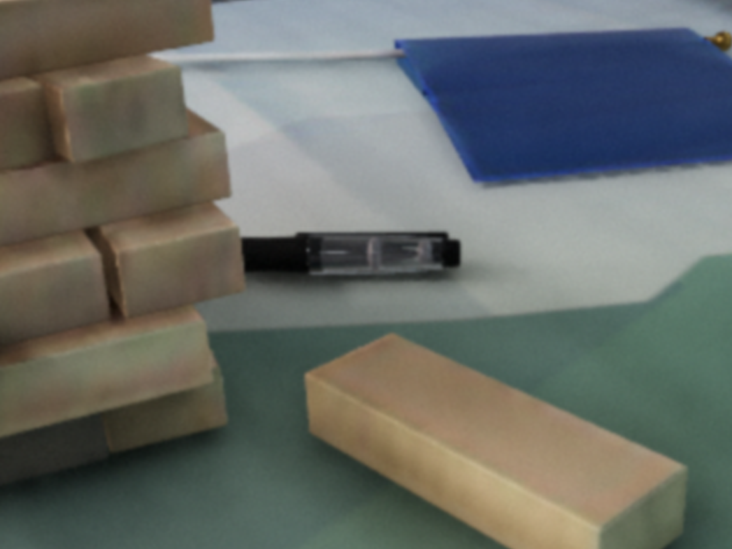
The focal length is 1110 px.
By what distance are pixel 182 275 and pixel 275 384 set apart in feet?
0.15

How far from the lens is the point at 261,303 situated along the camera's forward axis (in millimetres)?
294

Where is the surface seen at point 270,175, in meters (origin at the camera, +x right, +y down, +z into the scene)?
(-0.033, -0.034, 0.388)

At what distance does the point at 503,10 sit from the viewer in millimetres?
629

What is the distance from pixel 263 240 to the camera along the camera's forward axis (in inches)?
12.04

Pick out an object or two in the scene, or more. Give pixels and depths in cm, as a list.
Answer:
- wooden block (38, 38): 21.5 cm
- small blue flag (642, 91): 44.7 cm

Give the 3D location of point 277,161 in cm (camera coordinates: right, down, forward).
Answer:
(-3.1, -4.0, 40.1)

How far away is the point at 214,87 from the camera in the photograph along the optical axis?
1.649 ft

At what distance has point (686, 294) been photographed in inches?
11.21

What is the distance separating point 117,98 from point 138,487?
0.08 m

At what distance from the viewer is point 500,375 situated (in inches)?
9.91

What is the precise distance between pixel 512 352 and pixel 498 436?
0.06 m

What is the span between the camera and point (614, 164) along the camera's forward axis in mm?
374

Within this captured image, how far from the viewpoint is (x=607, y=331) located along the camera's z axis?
26.8cm

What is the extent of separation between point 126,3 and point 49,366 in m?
0.07
